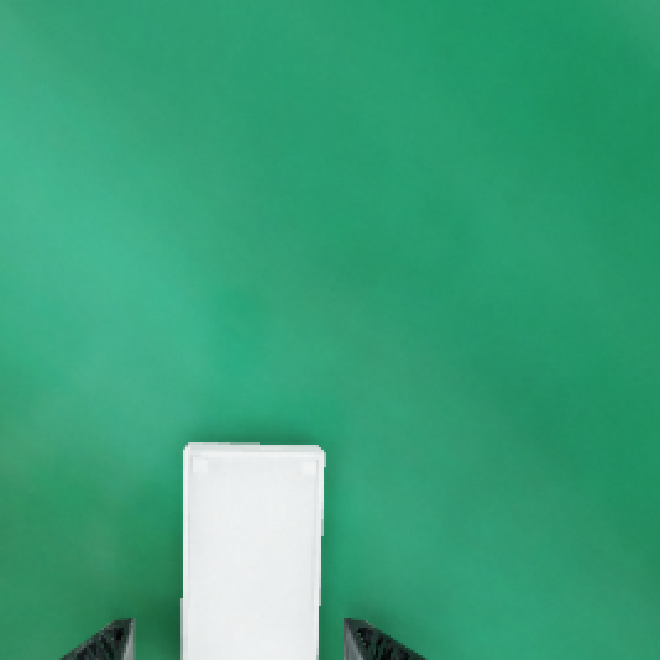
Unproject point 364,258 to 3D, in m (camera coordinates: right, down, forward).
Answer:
(0.006, -0.018, 0.126)

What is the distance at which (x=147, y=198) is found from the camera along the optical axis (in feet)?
0.366

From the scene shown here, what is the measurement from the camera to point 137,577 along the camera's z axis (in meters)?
0.106

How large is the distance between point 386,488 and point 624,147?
0.109 m

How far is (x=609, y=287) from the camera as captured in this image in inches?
5.61

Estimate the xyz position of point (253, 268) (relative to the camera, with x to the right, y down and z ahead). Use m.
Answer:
(-0.023, -0.016, 0.118)

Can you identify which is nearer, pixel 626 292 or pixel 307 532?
pixel 307 532

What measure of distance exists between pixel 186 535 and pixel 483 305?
0.102 metres

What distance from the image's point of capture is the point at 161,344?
111 mm

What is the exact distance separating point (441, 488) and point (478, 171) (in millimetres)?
86

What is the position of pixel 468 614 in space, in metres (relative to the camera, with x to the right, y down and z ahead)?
(0.037, 0.083, 0.130)

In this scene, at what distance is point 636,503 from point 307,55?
0.152 meters

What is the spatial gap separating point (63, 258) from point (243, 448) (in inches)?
2.84

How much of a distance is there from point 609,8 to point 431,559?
152mm

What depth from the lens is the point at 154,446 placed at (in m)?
0.109

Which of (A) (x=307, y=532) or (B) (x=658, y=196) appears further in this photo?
(B) (x=658, y=196)

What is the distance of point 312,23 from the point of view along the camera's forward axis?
0.125 meters

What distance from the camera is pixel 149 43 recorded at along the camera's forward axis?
113 mm

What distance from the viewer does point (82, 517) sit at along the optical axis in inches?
4.05

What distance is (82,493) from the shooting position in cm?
10.3
